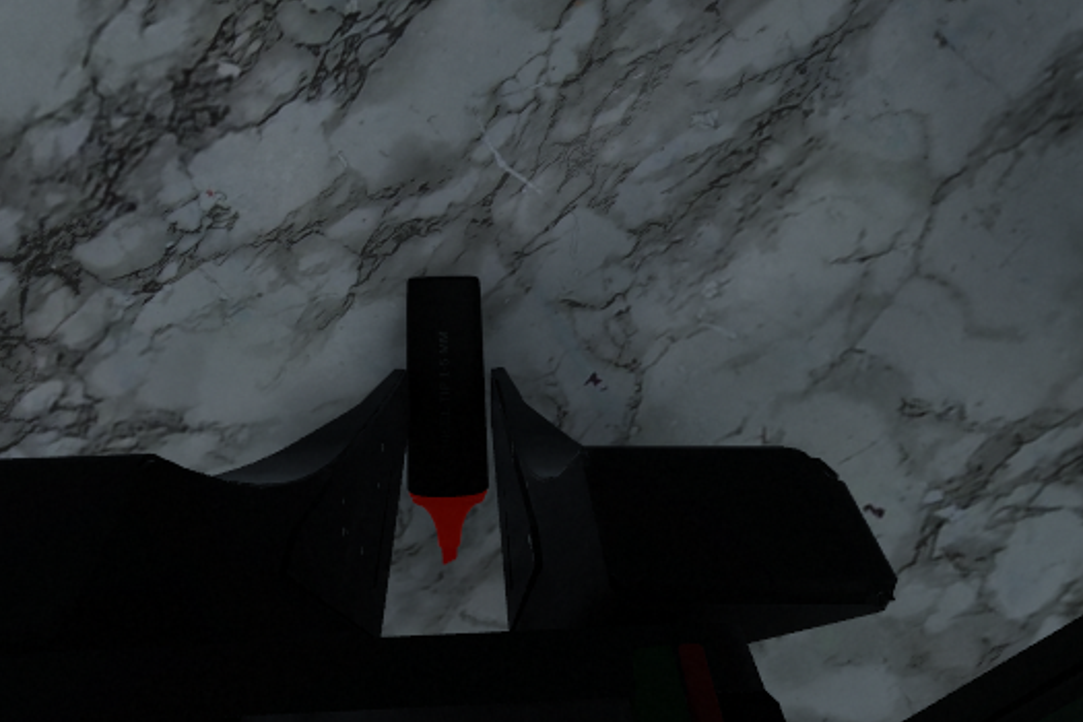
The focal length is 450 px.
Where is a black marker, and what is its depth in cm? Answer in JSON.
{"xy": [452, 477], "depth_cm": 14.3}
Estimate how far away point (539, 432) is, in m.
0.090
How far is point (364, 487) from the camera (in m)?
0.089
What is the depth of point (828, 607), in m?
0.030
